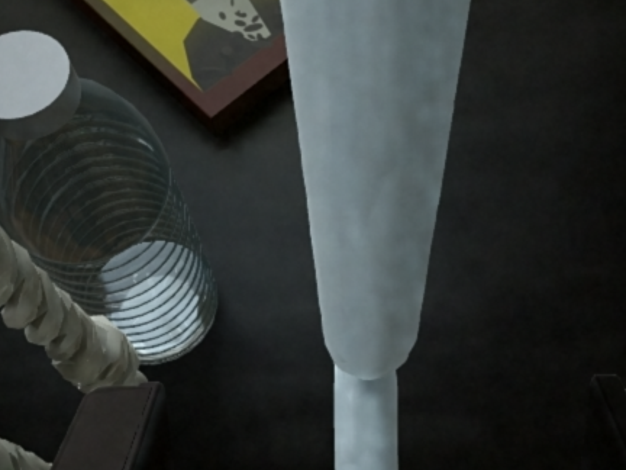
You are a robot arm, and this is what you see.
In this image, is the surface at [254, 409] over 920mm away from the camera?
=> No
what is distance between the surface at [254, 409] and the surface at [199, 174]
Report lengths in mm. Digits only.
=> 126
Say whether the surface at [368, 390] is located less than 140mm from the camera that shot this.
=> Yes
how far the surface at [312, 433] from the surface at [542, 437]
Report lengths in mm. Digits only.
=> 104
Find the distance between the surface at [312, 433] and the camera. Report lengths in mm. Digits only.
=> 418
